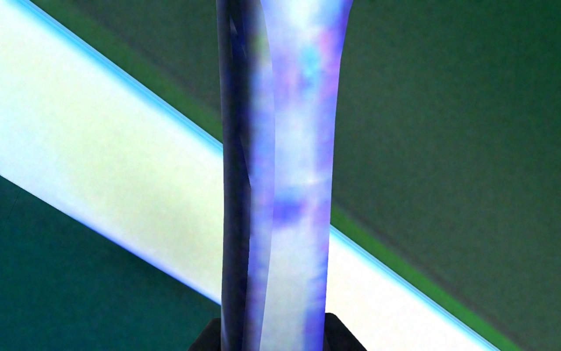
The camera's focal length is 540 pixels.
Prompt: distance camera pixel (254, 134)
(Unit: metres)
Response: around 0.064 m

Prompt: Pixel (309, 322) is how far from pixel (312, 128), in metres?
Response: around 0.029 m

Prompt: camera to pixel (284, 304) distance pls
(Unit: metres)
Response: around 0.075 m

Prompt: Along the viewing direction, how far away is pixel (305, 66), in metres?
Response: around 0.061 m

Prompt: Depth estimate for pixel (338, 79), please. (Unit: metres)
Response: around 0.063 m

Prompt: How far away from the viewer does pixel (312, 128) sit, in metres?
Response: around 0.064 m

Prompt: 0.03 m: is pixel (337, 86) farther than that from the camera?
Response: yes

